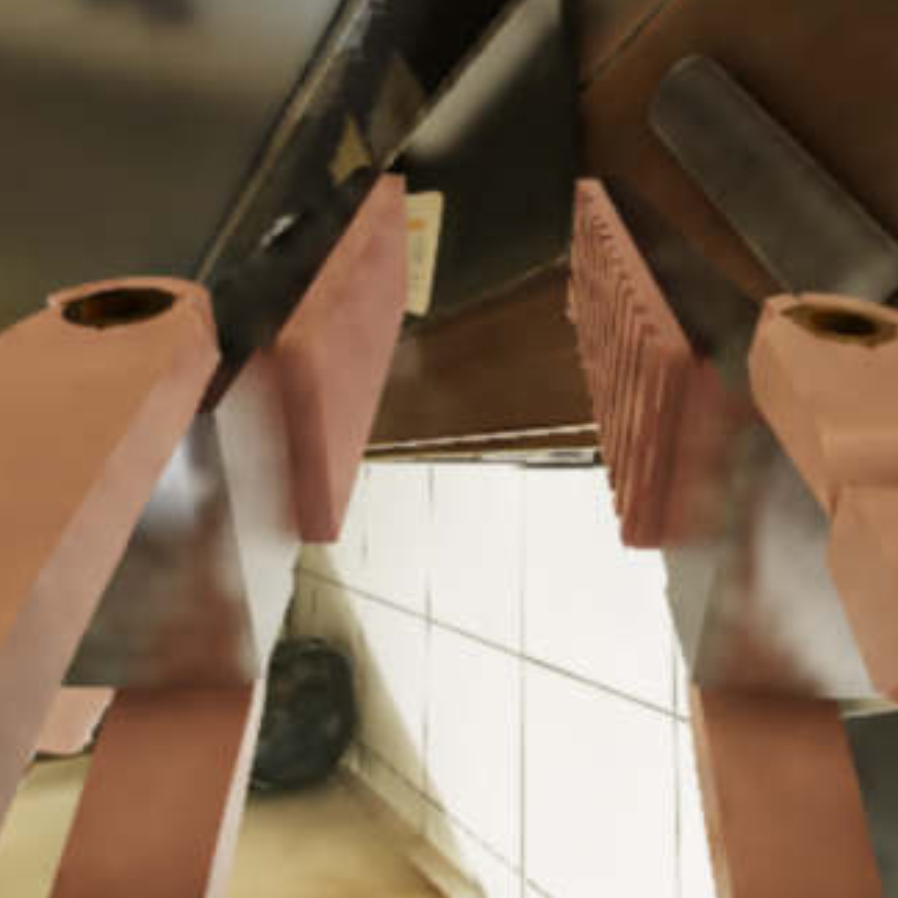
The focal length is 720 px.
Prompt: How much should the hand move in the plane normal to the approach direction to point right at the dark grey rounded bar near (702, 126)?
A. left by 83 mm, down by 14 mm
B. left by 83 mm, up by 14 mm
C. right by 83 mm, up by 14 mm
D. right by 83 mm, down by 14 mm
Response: D.

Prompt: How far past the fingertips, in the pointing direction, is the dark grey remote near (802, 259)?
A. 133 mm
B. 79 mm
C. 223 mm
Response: A.

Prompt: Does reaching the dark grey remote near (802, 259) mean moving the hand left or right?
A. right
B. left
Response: A.

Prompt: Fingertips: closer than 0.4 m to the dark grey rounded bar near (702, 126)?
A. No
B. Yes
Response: B.

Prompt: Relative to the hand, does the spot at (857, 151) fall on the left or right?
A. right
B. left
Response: A.

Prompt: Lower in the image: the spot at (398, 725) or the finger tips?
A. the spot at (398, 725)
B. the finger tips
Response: A.

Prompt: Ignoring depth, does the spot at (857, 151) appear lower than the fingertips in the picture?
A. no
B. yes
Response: A.

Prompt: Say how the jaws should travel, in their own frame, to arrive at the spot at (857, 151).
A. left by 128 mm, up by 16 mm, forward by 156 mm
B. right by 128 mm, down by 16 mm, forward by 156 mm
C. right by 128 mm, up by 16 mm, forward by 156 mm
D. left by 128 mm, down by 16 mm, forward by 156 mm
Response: B.

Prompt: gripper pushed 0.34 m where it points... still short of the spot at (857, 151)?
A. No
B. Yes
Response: A.

